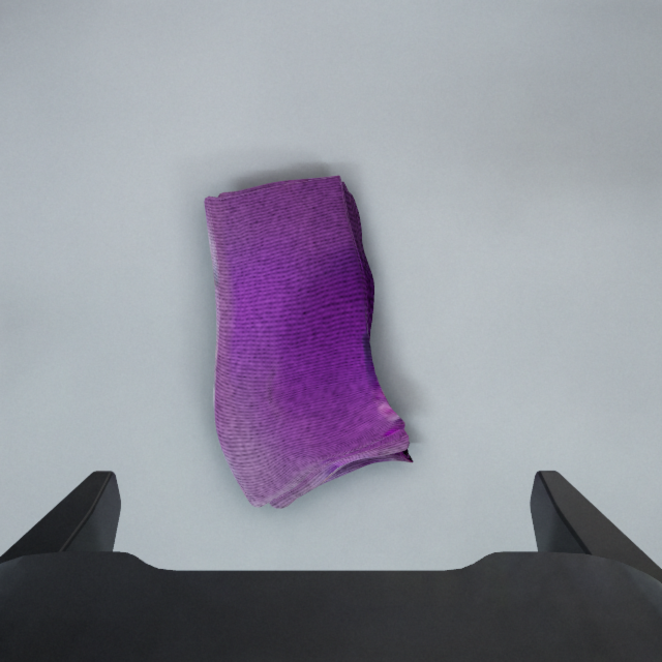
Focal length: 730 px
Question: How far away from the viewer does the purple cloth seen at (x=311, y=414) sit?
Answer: 33.7 centimeters.

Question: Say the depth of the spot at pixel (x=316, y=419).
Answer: 33.7 centimeters.

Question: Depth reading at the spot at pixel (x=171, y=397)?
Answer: 36.0 centimeters.

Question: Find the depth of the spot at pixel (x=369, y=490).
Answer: 36.0 centimeters.

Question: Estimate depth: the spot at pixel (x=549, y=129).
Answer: 37.5 centimeters.

